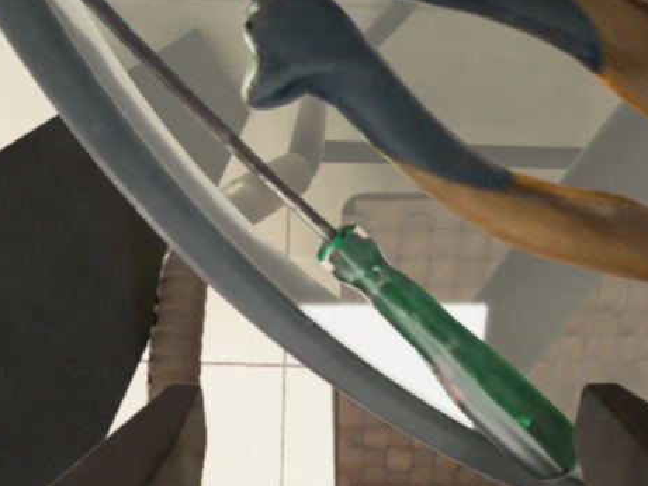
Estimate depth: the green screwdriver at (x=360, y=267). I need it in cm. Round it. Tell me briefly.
Around 16 cm.

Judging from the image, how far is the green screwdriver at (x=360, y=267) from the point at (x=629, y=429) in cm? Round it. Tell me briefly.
Close to 10 cm.

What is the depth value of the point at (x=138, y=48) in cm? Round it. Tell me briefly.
Around 15 cm.

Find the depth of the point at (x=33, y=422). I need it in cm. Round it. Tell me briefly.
It's about 28 cm away.

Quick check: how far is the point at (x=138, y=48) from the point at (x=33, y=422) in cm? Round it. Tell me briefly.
Best guess: 20 cm.

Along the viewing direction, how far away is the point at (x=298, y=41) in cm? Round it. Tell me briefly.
13 cm.

